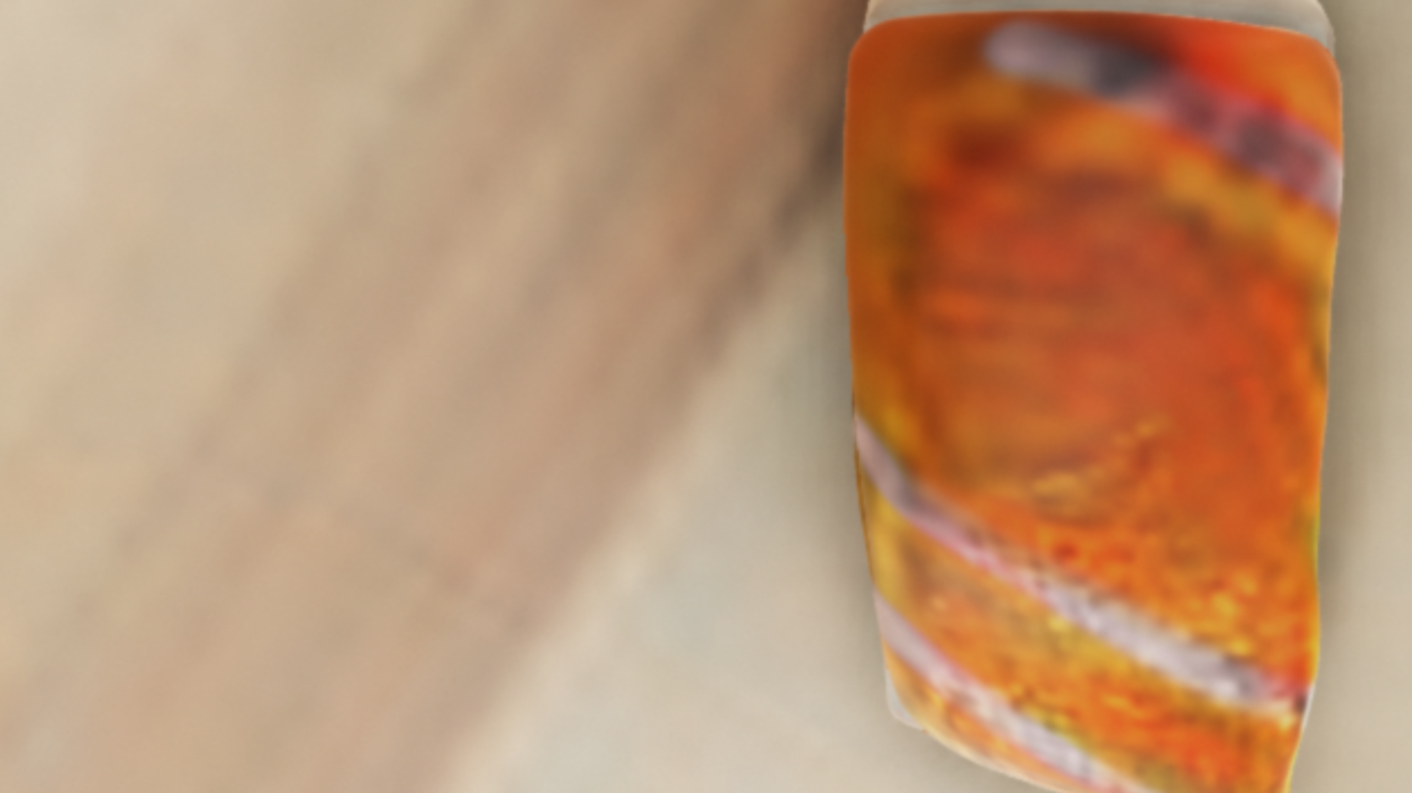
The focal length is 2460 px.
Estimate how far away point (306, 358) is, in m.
0.173
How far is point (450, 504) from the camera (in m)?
0.174
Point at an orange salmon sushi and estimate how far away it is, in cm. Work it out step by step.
Location: (1186, 151)
Endpoints: (852, 383), (1328, 383)
Apparent span = 1328 - 852 = 476 px
Real span: about 2.9 cm
Distance from the camera = focal length * real span / apparent span = 2460 * 2.9 / 476 = 15.0 cm
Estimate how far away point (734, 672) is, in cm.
17.6
